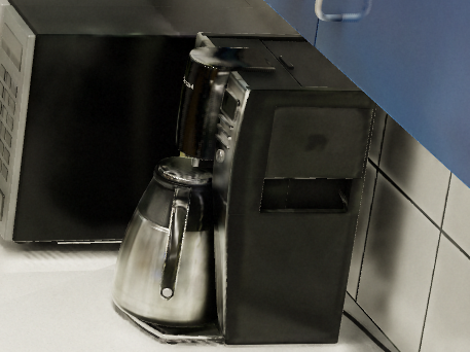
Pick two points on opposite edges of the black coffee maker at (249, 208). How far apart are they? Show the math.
Physical span: about 41.9 cm
Opposite edges: (228, 344), (278, 34)
Span in the image = sqrt((278 - 228)^2 + (344 - 34)^2) = 314 px
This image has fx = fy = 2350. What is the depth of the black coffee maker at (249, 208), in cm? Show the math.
Distance from the camera = focal length * physical span / span in the image = 2350 * 41.9 / 314 = 313.6 cm
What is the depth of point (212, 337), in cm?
307.3
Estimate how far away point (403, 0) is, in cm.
227.5
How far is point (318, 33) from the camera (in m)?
2.466
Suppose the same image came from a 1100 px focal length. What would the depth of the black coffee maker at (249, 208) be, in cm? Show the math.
Distance from the camera = focal length * physical span / span in the image = 1100 * 41.9 / 314 = 146.8 cm
